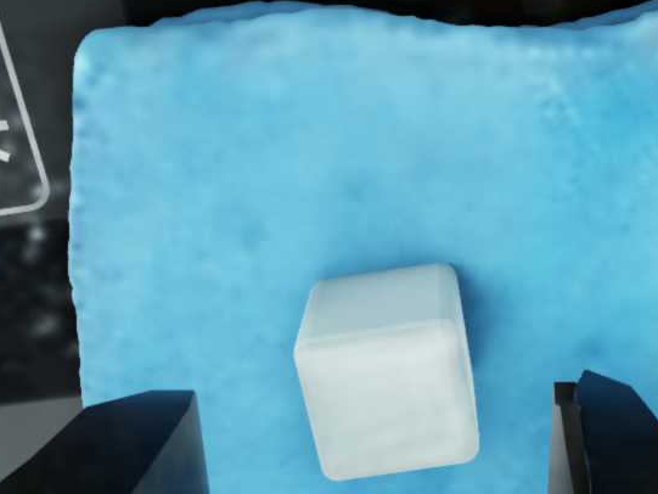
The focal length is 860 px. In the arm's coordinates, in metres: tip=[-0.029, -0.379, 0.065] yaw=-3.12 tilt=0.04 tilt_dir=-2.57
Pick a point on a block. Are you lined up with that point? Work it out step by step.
Block: pixel (383, 387)
Going straight down, the gripper lands at: (378, 394)
Error right in the image ≈ 0.001 m
Error up in the image ≈ 0.001 m
Image right, in the arm's axes = (cos(yaw), sin(yaw)) = (cos(-3.12), sin(-3.12)) = (-1.000, -0.022)
Image up, in the arm's axes = (-sin(yaw), cos(yaw)) = (0.022, -1.000)
Move = error right * image right + error up * image up = 0.001 * (-1.000, -0.022) + 0.001 * (0.022, -1.000) = (-0.001, -0.001) m
Target = tip + move = (-0.029, -0.379) + (-0.001, -0.001) = (-0.030, -0.380) m
Length of the move = sqrt((-0.001)^2 + (-0.001)^2) = 0.001 m
Lined up (within 0.02 m)? 0.001 < 0.02, so yes
